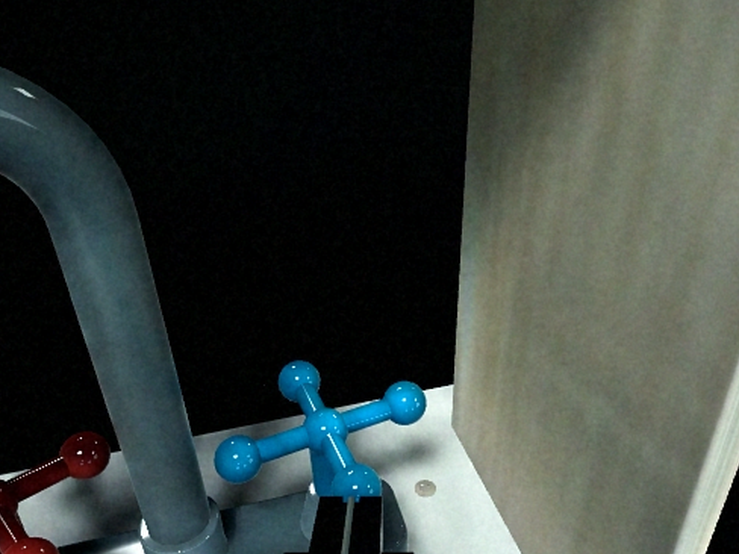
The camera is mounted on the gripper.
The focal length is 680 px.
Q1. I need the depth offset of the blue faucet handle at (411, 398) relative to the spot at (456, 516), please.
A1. -4.2cm

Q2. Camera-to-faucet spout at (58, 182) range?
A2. 12.9cm

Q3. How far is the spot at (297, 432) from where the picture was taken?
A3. 18.6cm

